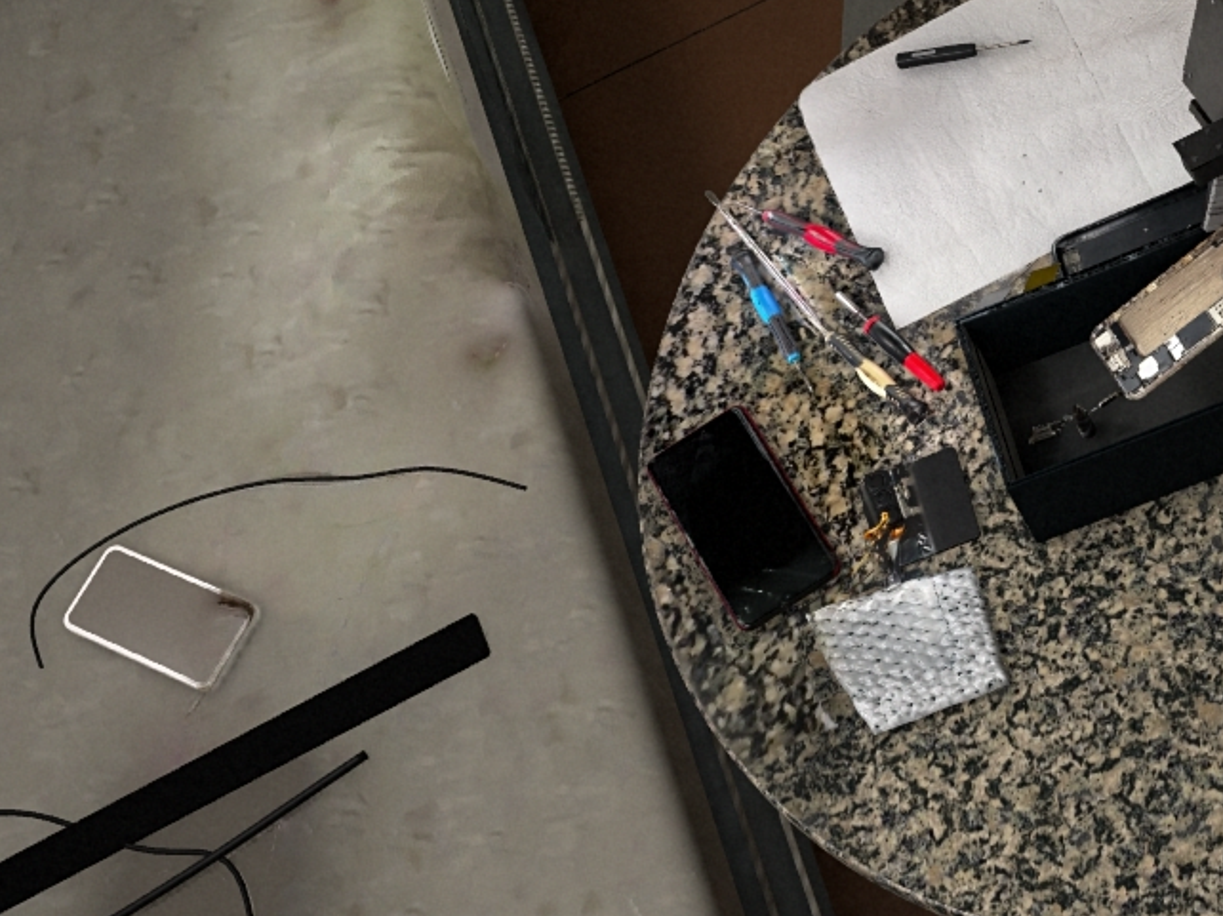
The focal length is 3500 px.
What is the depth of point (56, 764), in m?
2.70
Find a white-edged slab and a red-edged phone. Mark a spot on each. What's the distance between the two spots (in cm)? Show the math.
White-edged slab: pixel (111, 614), depth ≈ 274.0 cm
Red-edged phone: pixel (770, 566), depth ≈ 228.0 cm
Offset in the image plane ≈ 51.1 cm
Depth offset = 274.0 − 228.0 = 46.0 cm
Straight-line distance = √(offset in the image plane² + depth offset²) = √(51.1² + 46.0²) = 68.8 cm
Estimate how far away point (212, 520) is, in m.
2.76
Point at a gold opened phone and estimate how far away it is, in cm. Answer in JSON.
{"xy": [1185, 322], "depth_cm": 214.6}
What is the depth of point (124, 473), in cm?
281.4
